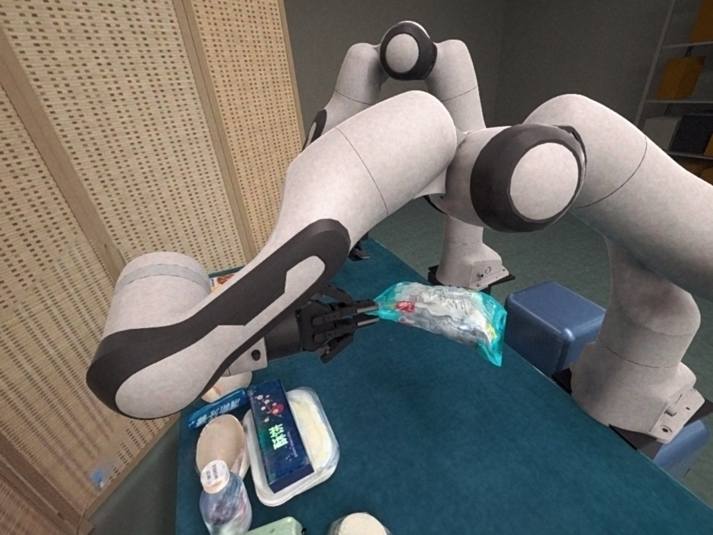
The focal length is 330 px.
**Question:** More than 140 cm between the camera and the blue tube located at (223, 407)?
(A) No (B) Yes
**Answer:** (A) No

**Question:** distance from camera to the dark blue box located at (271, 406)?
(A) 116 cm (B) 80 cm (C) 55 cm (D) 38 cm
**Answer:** (C) 55 cm

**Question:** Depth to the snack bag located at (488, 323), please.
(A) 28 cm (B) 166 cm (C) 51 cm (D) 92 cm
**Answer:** (C) 51 cm

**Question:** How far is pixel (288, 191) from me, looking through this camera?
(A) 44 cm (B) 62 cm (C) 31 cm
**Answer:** (C) 31 cm

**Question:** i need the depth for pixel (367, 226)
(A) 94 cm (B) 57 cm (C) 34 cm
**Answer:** (C) 34 cm

